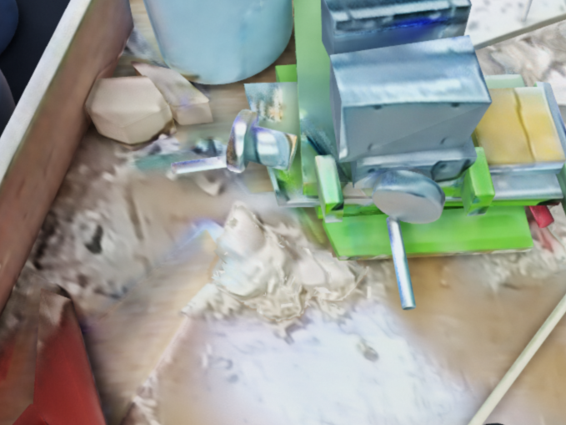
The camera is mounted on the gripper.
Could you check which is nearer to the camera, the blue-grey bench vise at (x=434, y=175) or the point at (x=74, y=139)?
the blue-grey bench vise at (x=434, y=175)
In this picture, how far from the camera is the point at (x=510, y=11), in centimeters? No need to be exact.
49 centimeters
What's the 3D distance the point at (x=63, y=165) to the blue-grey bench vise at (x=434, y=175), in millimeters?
263 millimeters
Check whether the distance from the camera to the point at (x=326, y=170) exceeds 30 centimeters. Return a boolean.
true
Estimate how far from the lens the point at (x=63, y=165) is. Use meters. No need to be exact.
0.45 meters
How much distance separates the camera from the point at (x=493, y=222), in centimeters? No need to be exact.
42 centimeters
